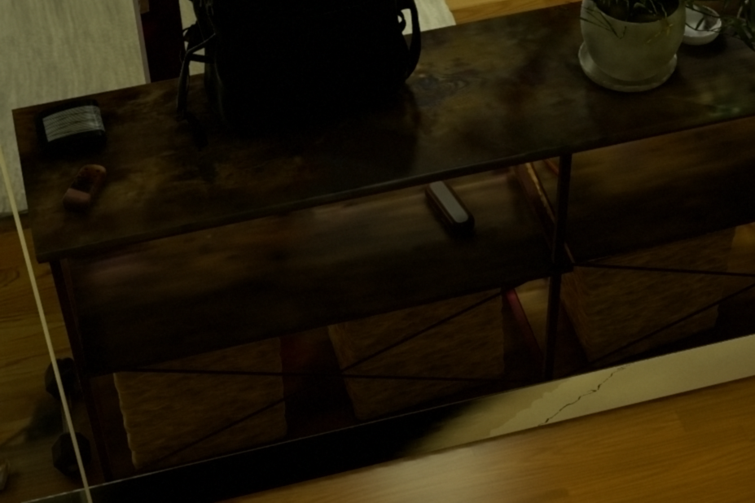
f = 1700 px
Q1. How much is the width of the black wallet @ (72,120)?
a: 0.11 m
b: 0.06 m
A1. a: 0.11 m

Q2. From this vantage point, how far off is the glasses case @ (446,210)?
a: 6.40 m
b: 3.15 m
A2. b: 3.15 m

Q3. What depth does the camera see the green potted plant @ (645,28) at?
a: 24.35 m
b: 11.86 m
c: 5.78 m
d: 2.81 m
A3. d: 2.81 m

